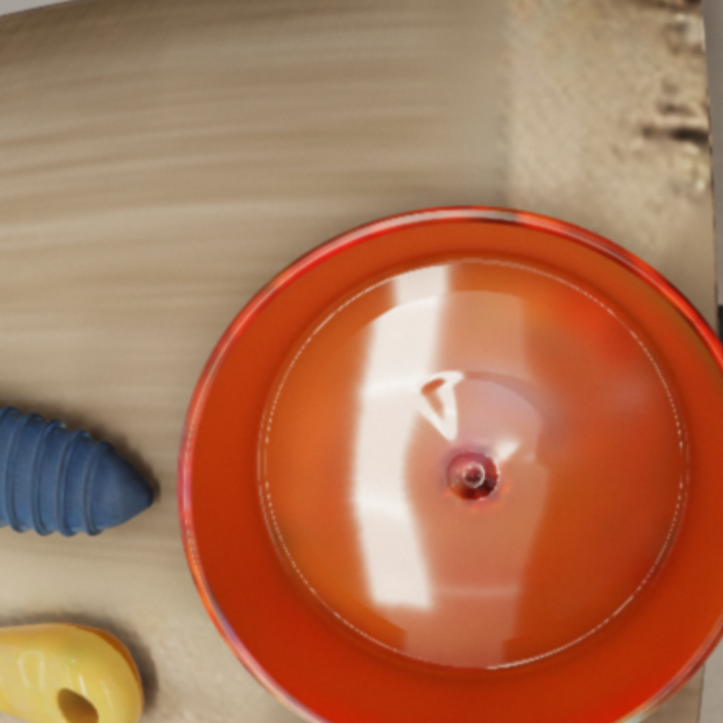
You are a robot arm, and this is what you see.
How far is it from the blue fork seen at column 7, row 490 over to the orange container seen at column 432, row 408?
about 83 millimetres
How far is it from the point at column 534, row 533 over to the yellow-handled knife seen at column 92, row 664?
about 91 millimetres
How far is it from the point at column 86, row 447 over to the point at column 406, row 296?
about 67 millimetres
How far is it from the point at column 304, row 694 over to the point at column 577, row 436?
about 65 millimetres
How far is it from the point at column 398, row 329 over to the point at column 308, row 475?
about 31 millimetres
